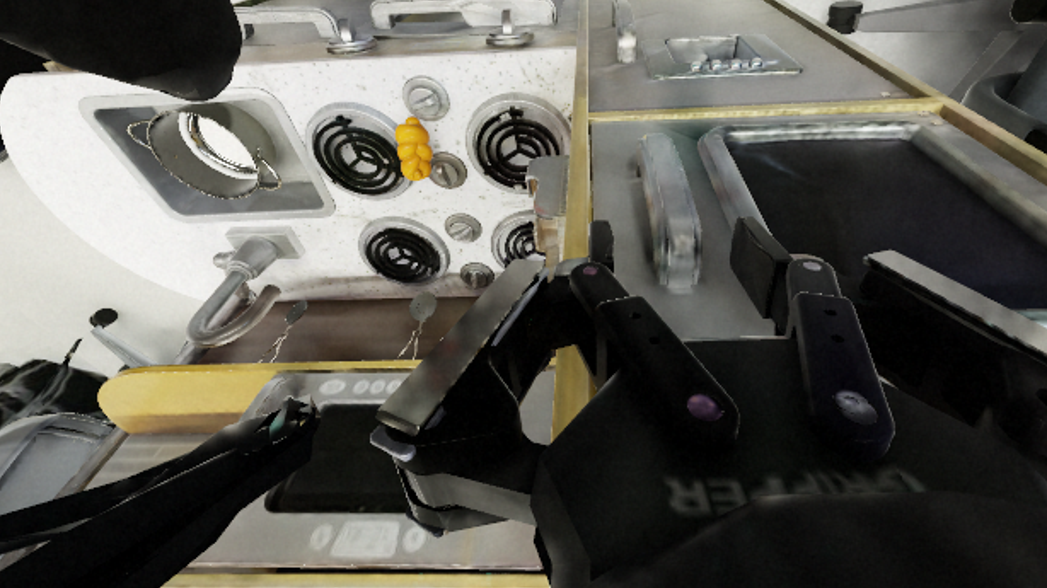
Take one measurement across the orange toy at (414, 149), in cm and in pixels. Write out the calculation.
Physical size ≈ 7.6 cm
Edges: (408, 117), (420, 180)
Size in the image = √((420 − 408)² + (180 − 117)²) = 64 px
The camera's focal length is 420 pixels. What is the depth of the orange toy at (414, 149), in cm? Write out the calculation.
Distance = focal length × physical size / size in the image = 420 × 7.6 / 64 = 49.9 cm
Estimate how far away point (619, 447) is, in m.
0.072
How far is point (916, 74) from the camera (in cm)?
101.5
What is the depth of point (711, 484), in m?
0.066
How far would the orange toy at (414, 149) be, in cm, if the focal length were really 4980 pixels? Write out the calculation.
Distance = focal length × physical size / size in the image = 4980 × 7.6 / 64 = 591.4 cm
